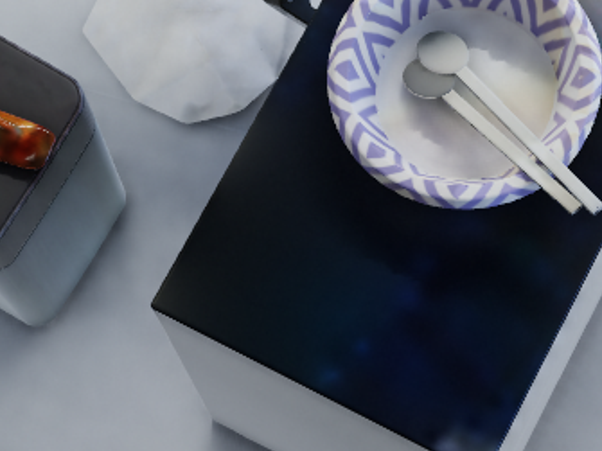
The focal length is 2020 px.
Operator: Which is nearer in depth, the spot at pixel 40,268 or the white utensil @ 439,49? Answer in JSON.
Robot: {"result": "white utensil @ 439,49"}
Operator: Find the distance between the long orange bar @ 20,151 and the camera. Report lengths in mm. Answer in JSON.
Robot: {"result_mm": 1228}
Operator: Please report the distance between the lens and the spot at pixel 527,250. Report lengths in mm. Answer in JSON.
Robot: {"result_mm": 1085}
